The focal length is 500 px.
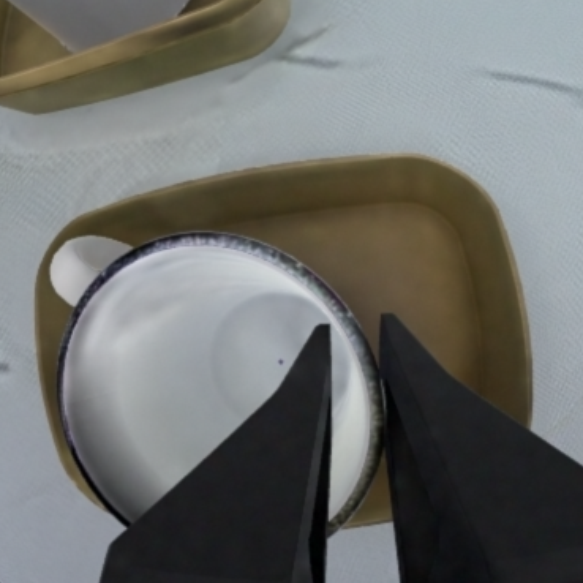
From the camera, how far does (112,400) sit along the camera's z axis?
0.427 ft

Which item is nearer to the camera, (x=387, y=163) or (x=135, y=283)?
(x=135, y=283)

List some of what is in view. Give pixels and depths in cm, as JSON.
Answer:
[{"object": "gold container", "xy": [168, 62], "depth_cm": 18.1}]

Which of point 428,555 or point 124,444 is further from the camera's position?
point 124,444

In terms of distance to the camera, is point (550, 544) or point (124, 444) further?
point (124, 444)

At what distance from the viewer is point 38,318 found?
17.6 centimetres

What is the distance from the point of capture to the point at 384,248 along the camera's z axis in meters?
0.19

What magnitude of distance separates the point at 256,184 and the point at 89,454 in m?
0.10

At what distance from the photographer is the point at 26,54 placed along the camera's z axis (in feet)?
0.70

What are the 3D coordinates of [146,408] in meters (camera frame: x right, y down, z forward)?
(-0.043, 0.035, 0.144)

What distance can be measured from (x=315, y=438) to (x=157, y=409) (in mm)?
95

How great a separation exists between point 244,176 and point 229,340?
0.06m

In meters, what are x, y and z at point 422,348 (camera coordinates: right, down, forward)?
(0.023, 0.010, 0.088)

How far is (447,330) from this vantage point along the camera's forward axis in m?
0.18

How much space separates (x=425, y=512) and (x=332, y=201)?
4.83 inches

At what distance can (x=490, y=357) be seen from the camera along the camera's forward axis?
17.0 centimetres

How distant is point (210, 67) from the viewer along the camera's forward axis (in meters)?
0.20

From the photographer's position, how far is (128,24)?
0.18 meters
